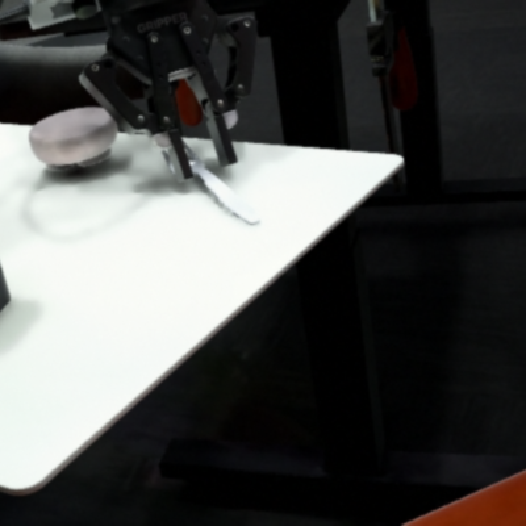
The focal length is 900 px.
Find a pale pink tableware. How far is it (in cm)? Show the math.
Location: (78, 136)
Opposite edges: (30, 146), (118, 130)
Apparent size = sqrt((118 - 30)^2 + (146 - 130)^2) = 89 px
Physical size ≈ 7.3 cm
Depth = focal length * physical size / apparent size = 900 * 7.3 / 89 = 73.8 cm
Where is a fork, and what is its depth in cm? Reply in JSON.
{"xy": [249, 217], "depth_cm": 59.0}
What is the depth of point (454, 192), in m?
1.854
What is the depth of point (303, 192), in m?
0.616
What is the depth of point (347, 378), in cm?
112.3
